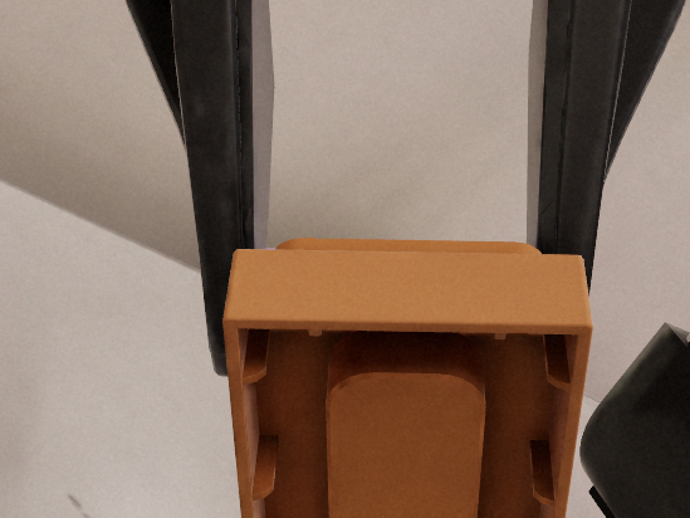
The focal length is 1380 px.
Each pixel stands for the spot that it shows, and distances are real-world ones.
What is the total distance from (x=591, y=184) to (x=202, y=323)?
20.28 inches

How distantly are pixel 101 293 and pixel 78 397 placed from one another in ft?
0.288

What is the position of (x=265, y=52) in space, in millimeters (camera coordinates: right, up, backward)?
(-10, 25, -169)

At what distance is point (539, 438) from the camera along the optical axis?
138mm

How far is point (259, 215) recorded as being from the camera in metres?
0.155

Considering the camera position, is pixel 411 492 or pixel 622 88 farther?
pixel 622 88

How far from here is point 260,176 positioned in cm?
15.8

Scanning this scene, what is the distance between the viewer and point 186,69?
14.6 cm

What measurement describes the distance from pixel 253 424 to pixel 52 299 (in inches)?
18.87

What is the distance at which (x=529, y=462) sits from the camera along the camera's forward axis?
14.0cm

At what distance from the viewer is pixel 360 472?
0.435 ft

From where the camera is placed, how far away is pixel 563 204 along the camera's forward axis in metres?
0.144

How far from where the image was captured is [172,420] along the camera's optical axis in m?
0.567

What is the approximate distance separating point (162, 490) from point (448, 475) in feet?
1.323

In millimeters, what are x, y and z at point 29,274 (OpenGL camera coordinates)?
(-138, -7, -605)

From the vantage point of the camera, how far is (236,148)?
0.479ft

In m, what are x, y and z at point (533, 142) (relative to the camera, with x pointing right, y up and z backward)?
(0.022, 0.014, -0.162)
